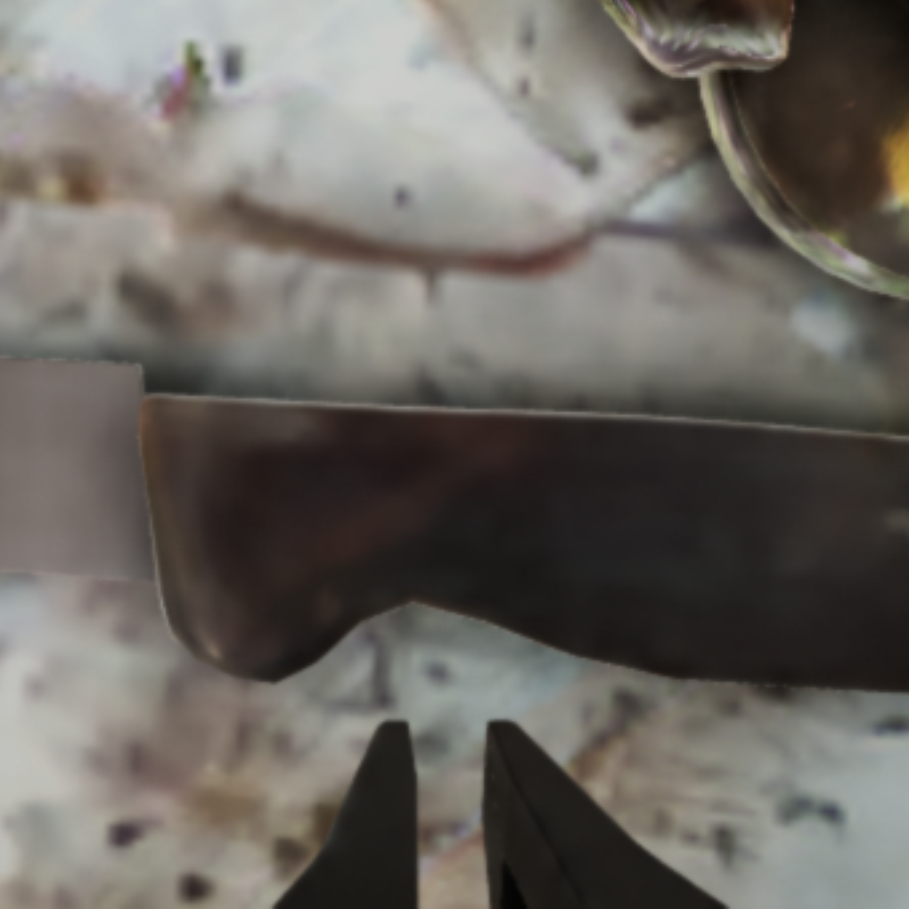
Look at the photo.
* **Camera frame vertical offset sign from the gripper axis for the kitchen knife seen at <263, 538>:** up
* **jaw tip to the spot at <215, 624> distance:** 3.4 centimeters
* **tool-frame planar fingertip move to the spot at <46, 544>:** left by 5.2 centimeters, up by 1.2 centimeters
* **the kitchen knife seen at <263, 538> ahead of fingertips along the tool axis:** 2.1 centimeters
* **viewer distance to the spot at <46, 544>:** 14.1 centimeters
